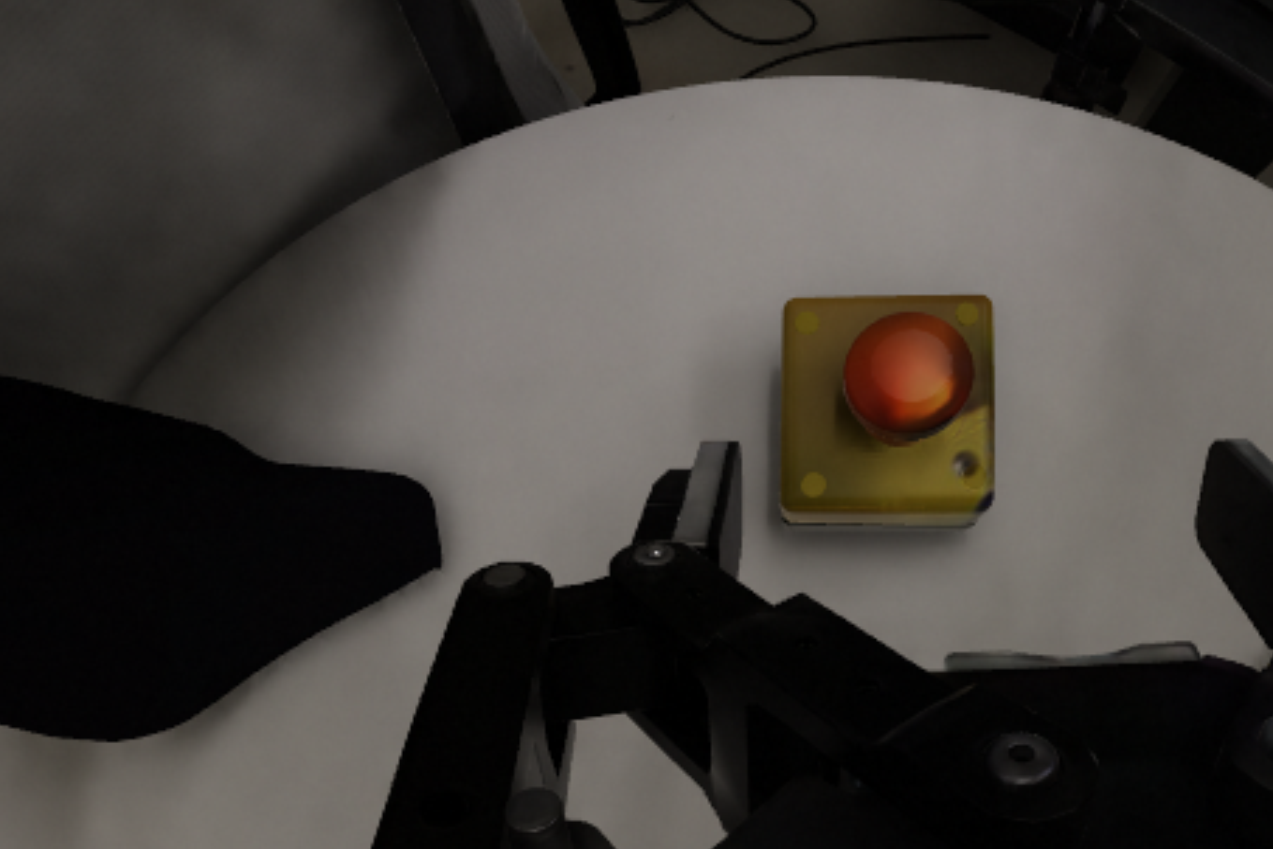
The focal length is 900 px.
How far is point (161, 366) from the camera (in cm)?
35.9
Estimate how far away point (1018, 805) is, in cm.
6.4
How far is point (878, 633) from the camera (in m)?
0.326
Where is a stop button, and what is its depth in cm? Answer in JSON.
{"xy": [864, 383], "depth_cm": 26.3}
